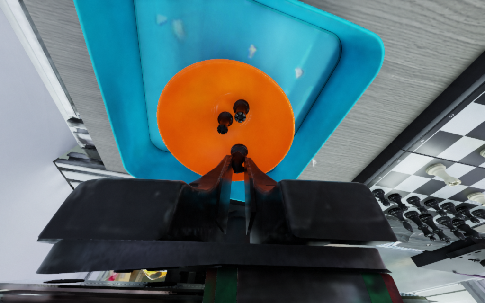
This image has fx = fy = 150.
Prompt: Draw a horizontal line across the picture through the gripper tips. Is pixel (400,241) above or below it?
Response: Below.

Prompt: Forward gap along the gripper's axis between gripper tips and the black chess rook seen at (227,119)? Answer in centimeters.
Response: 4.4 centimeters.

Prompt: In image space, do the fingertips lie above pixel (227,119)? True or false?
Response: False.

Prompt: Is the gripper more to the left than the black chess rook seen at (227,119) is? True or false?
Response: False.

